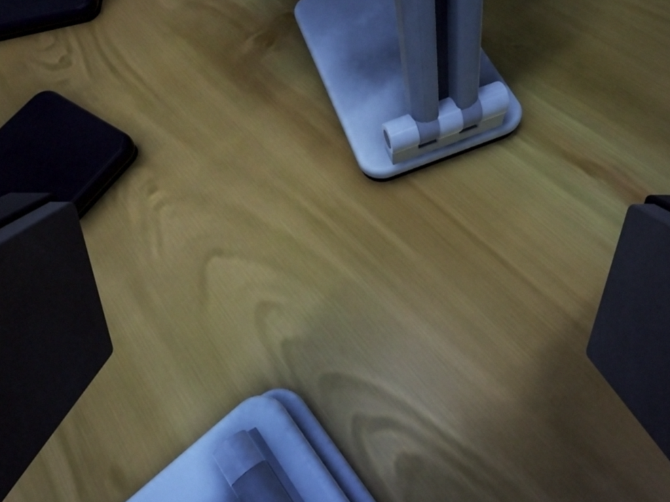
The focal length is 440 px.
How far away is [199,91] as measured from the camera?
0.689ft

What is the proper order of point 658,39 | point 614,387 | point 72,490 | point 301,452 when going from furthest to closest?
point 658,39 > point 72,490 > point 301,452 > point 614,387

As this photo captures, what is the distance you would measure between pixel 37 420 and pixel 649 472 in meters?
0.147

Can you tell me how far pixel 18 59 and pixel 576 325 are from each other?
11.76 inches

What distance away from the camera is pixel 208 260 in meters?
0.172

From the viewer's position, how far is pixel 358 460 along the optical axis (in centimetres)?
13.5

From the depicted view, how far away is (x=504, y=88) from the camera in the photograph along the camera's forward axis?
152 millimetres

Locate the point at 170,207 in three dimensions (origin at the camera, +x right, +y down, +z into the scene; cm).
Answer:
(-6.9, -1.8, 18.5)

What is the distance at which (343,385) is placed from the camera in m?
0.145

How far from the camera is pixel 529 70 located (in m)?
0.184

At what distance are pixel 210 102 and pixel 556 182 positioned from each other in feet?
0.502

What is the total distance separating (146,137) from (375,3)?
122 mm

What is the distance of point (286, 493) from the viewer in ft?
0.373

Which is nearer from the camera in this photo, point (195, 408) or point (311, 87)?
point (195, 408)

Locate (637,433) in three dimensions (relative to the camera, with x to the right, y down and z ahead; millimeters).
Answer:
(87, 53, 126)

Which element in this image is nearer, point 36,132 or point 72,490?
point 72,490

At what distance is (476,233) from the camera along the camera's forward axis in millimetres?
159
